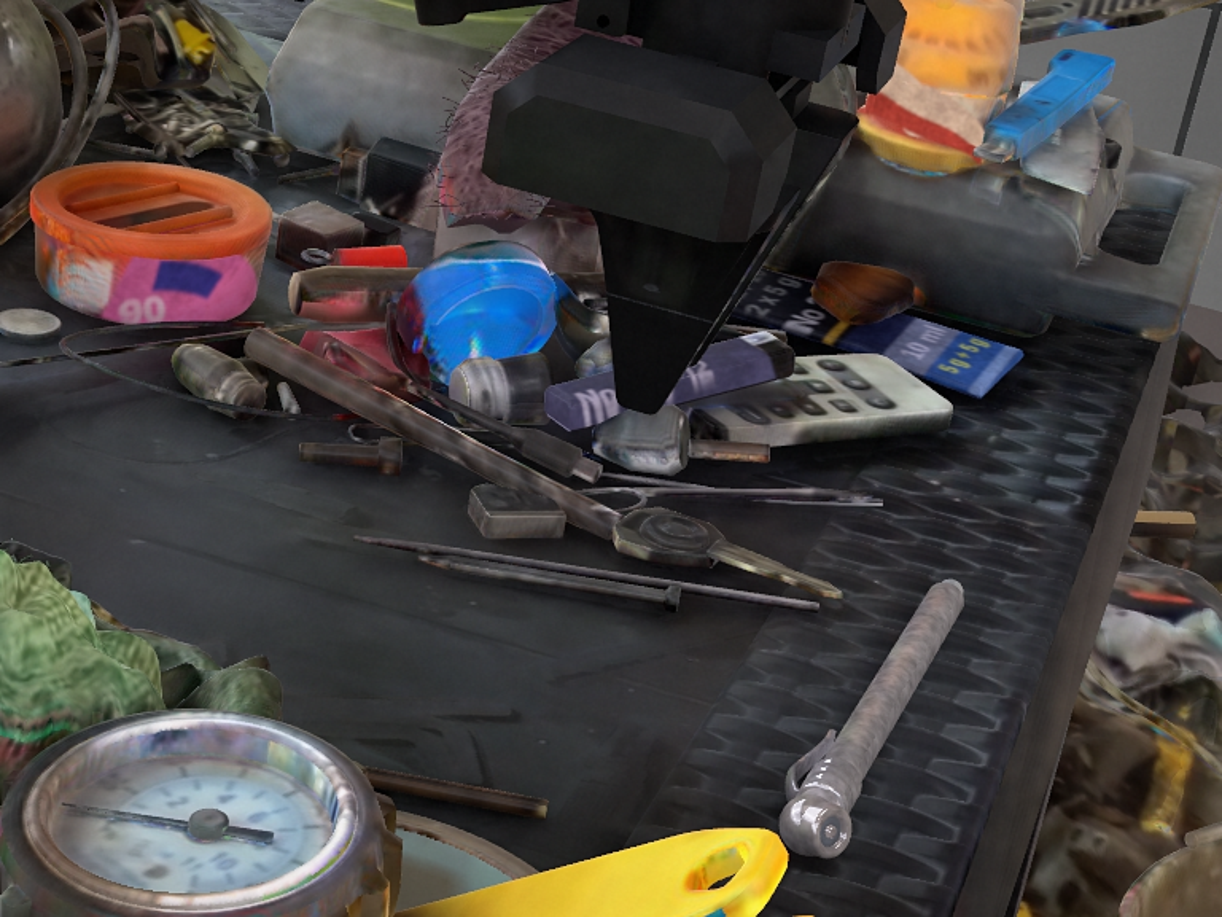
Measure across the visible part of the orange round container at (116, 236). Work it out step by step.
Real size ≈ 6.8 cm
Edges: (35, 243), (266, 243)
Apparent size = 266 - 35 = 231 px
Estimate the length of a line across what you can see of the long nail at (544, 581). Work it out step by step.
Real size ≈ 6.2 cm
Edges: (436, 566), (679, 600)
Apparent size = √((679 - 436)² + (600 - 566)²) = 245 px
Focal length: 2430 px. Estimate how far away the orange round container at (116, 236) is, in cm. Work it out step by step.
Distance = focal length × real size / apparent size = 2430 × 6.8 / 231 = 71.5 cm
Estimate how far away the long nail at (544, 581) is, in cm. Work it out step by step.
Distance = focal length × real size / apparent size = 2430 × 6.2 / 245 = 61.5 cm
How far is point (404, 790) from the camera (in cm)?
51.6
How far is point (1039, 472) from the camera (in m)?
0.728
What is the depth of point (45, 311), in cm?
72.4
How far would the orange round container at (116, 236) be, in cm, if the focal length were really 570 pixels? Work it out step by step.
Distance = focal length × real size / apparent size = 570 × 6.8 / 231 = 16.8 cm
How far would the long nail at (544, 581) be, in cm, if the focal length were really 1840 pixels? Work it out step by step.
Distance = focal length × real size / apparent size = 1840 × 6.2 / 245 = 46.6 cm
